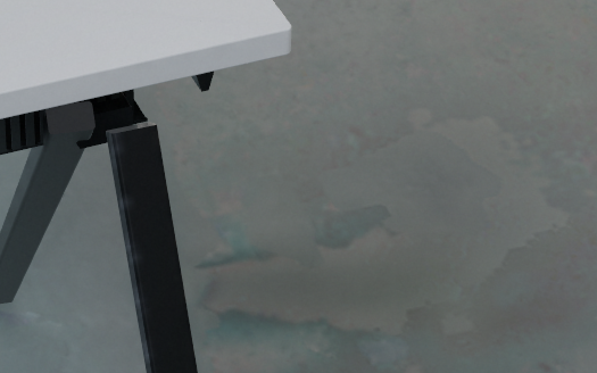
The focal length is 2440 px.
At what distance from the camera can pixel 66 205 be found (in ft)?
9.482

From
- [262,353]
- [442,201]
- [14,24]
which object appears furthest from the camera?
[442,201]

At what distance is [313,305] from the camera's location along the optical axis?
2762 mm

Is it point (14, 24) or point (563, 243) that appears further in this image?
point (563, 243)

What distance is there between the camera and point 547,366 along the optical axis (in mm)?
2693

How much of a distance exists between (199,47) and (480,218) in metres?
1.069

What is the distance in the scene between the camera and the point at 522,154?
299.7 cm

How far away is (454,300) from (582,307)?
0.146m

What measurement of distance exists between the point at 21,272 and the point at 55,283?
0.247m

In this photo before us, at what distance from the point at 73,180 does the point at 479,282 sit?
50.9 centimetres

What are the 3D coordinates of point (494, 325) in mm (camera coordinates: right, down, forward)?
(220, 157, 2744)

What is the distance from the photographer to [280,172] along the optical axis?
2953 millimetres

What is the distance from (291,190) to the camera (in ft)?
9.600

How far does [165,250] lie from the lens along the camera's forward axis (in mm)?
1855

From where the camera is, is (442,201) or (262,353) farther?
(442,201)

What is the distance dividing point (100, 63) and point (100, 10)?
0.071 metres

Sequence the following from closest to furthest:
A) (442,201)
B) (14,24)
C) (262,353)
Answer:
1. (14,24)
2. (262,353)
3. (442,201)

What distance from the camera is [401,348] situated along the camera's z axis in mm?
2709

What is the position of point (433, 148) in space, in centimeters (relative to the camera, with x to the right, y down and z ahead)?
(16.7, -4.7, 300.1)

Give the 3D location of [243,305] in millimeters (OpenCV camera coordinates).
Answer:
(-62, 134, 2758)

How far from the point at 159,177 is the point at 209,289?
93.9cm

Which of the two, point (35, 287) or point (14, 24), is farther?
point (35, 287)

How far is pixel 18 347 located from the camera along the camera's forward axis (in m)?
2.690
